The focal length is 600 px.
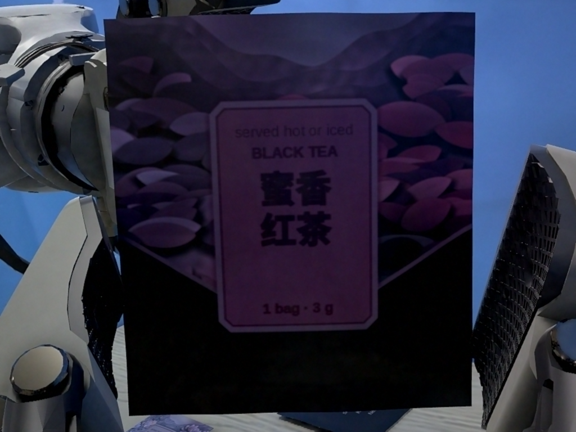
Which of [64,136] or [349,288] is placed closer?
[349,288]

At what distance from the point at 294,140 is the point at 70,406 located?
7.0 cm

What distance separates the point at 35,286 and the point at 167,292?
3.5cm

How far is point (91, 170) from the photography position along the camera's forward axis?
0.250m

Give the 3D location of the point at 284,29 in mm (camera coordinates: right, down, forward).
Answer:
(-1, -39, 126)

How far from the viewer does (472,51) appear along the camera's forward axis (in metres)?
0.130

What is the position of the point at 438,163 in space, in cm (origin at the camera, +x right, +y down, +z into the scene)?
(3.3, -1.2, 13.3)

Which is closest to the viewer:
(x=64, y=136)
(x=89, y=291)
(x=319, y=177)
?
(x=89, y=291)

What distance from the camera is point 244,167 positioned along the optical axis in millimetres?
130

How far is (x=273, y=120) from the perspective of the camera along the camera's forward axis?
128 mm

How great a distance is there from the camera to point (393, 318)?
13.6cm

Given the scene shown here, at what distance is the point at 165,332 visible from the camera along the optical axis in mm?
137

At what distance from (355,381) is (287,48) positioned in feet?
0.249

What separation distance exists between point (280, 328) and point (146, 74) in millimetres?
63

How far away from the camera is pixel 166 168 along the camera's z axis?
131mm

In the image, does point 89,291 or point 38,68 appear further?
point 38,68

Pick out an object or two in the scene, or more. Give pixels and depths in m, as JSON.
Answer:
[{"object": "pink label black packet", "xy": [359, 142], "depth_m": 0.130}]

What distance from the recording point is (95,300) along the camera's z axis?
0.111 metres
